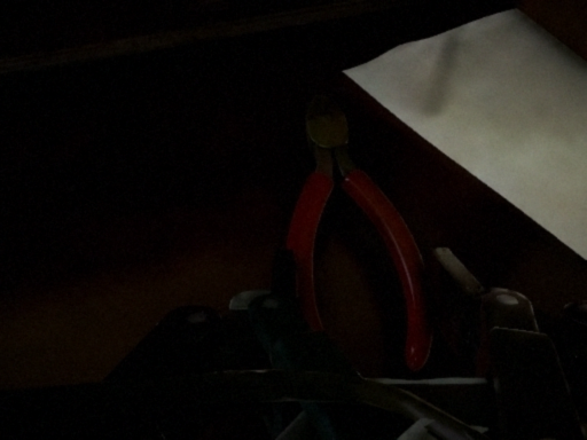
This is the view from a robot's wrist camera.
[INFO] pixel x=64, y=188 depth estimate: 21.5cm
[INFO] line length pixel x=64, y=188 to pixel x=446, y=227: 17.1cm
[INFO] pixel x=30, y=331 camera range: 17.8cm
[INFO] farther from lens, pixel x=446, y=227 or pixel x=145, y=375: pixel x=446, y=227
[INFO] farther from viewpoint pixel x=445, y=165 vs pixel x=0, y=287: pixel x=445, y=165
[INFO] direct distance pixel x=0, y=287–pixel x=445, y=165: 19.9cm
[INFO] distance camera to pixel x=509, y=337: 10.0cm
